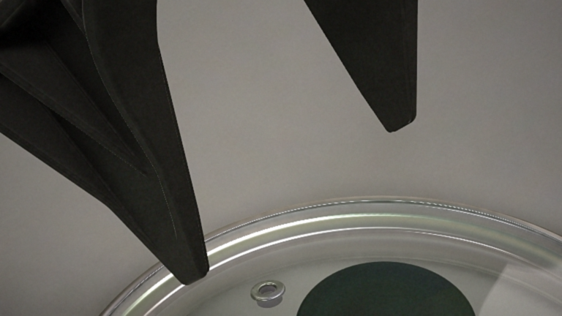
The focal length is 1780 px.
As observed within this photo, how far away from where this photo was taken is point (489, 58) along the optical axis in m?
0.665

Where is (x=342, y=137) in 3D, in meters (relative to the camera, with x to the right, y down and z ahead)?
(0.022, -0.007, 0.635)

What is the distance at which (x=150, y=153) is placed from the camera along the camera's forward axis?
1.339 ft

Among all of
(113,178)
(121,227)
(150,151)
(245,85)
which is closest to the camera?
(150,151)

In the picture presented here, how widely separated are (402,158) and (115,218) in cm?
10.3

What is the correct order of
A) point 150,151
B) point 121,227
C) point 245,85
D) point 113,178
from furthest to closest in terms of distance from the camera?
point 245,85 → point 121,227 → point 113,178 → point 150,151

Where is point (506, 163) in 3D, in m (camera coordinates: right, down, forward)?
(0.079, 0.002, 0.623)

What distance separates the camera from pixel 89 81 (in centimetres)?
41.6

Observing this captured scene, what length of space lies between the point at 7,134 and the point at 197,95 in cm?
22.4

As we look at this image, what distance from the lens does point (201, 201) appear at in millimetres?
613

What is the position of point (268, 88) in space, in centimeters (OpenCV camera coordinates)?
(-0.4, -2.6, 65.6)

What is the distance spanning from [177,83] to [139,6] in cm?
28.0

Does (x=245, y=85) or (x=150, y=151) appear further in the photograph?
(x=245, y=85)

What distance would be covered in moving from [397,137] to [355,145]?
0.051 ft

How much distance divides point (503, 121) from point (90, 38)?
0.947 feet

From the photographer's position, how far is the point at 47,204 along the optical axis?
61.4 centimetres

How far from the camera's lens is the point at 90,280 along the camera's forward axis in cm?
58.7

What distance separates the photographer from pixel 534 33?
0.676m

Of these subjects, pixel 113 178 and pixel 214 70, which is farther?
pixel 214 70

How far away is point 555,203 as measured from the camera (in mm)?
607

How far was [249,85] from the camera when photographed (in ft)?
2.158
